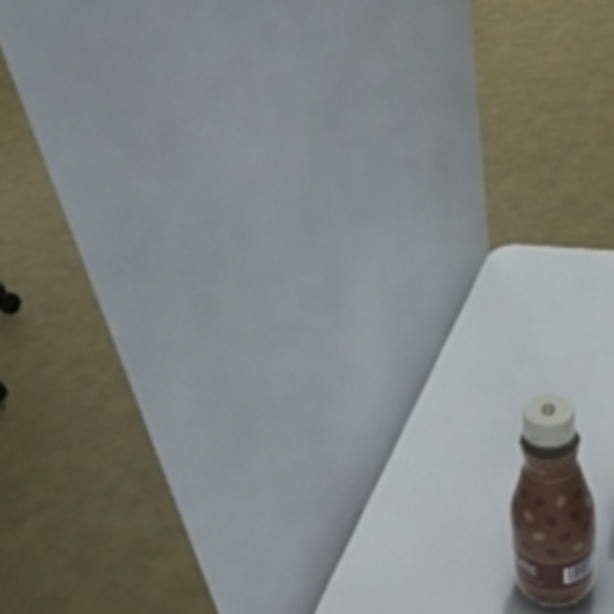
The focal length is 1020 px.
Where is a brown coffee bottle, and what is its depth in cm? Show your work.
Location: (569, 514)
Edge pixels: (509, 516), (596, 516)
Span in pixels = 596 - 509 = 87 px
Actual span: about 5.6 cm
Distance = focal length * actual span / span in pixels = 1020 * 5.6 / 87 = 65.7 cm
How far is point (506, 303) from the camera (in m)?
0.998
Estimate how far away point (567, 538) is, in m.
0.665
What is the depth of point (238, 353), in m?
0.591
